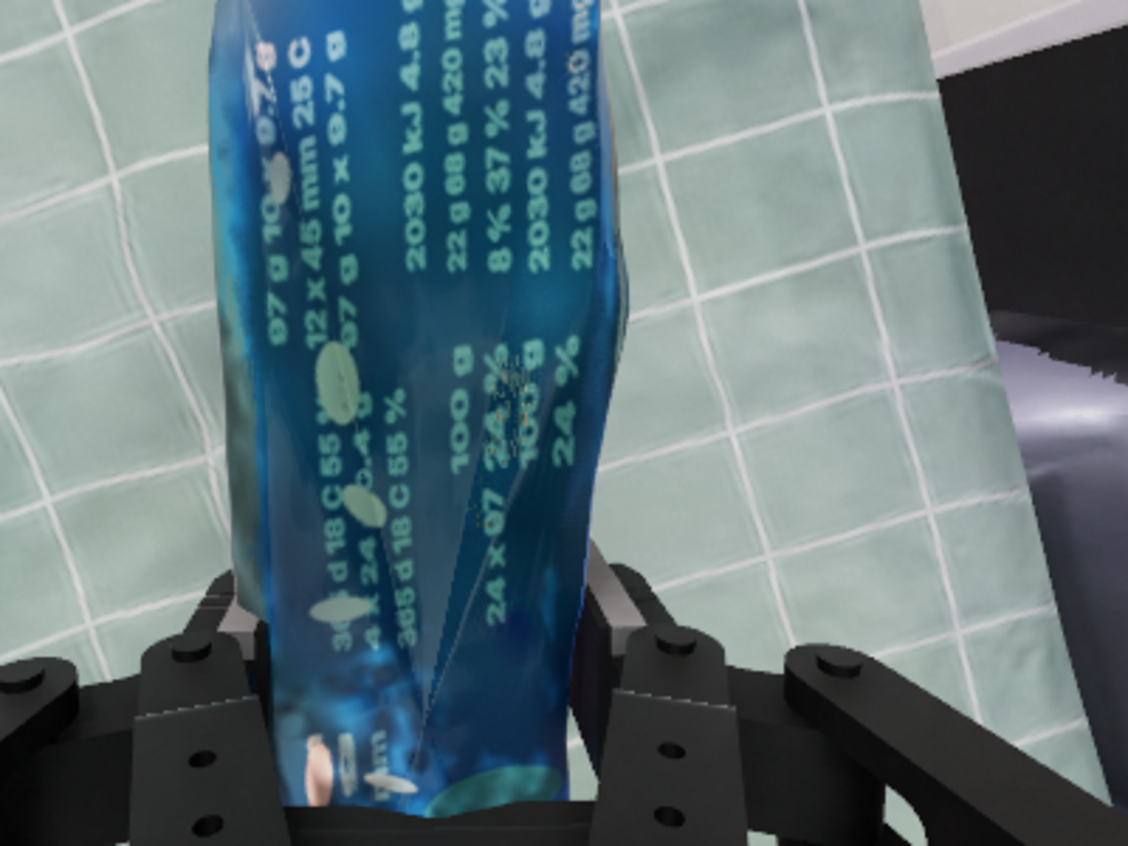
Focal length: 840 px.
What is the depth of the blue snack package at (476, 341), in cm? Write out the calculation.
Real size ~ 5.3 cm
Edge pixels: (220, 358), (625, 332)
Apparent size = sqrt((625 - 220)**2 + (358 - 332)**2) = 406 px
Distance from the camera = focal length * real size / apparent size = 840 * 5.3 / 406 = 11.0 cm
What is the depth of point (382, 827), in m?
0.077
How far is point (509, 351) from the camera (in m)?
0.107
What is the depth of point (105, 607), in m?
0.237
